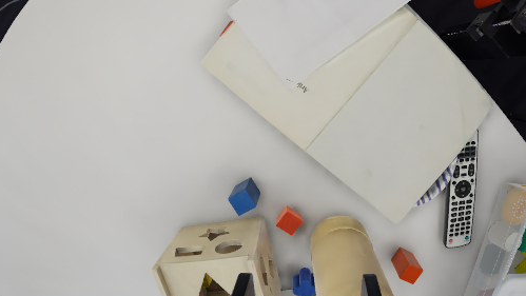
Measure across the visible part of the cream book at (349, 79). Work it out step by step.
Physical size ≈ 23.9 cm
Endpoints: (297, 144), (407, 10)
Size in the image = √((407 - 297)² + (144 - 10)²) = 173 px
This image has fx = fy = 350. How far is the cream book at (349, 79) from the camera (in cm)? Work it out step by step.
Distance = focal length × physical size / size in the image = 350 × 23.9 / 173 = 48.4 cm
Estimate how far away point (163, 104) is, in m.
0.492
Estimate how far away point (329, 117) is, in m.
0.464
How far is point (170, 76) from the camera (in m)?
0.485
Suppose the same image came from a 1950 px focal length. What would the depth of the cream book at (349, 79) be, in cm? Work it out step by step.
Distance = focal length × physical size / size in the image = 1950 × 23.9 / 173 = 269.4 cm
